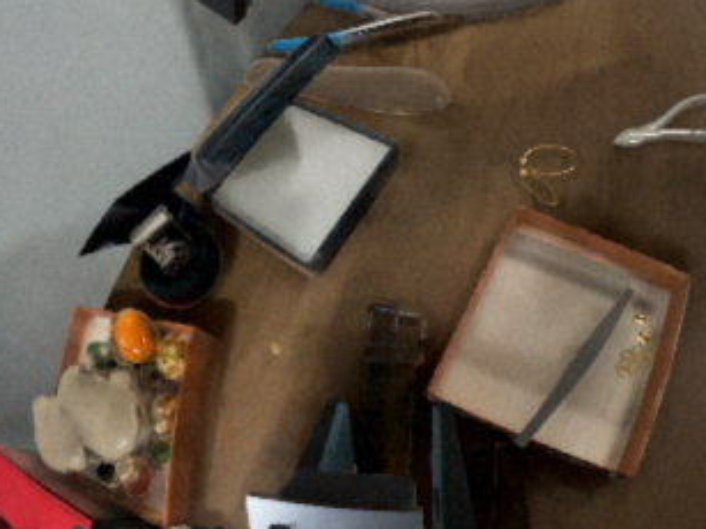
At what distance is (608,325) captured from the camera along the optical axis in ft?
0.470

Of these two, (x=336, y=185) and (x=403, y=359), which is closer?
(x=403, y=359)

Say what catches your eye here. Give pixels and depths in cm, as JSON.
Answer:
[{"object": "round black holder", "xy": [166, 279], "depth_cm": 20.5}, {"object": "clear plastic strip", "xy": [389, 100], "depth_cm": 23.6}, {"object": "grey tweezers", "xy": [599, 336], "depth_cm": 14.1}, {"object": "dark blue jewellery box", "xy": [279, 148], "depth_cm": 22.8}]

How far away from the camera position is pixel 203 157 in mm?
143

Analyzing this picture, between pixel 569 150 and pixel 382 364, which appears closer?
pixel 382 364

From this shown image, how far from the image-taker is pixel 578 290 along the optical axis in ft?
0.534

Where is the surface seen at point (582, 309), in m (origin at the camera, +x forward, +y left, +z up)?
(0.159, -0.098, -0.021)

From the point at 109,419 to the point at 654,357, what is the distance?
0.231 metres

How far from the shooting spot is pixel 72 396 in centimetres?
15.8

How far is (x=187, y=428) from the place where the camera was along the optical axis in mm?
169

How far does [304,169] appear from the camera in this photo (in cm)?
21.7

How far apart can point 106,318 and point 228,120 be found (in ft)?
0.477

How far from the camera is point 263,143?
0.765 feet

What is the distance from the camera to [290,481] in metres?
0.067

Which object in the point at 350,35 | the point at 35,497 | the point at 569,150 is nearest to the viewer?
the point at 35,497

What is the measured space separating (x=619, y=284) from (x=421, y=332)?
3.61 inches

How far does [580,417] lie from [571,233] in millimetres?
78

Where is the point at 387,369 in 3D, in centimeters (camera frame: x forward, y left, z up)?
(16.9, -1.3, -4.3)
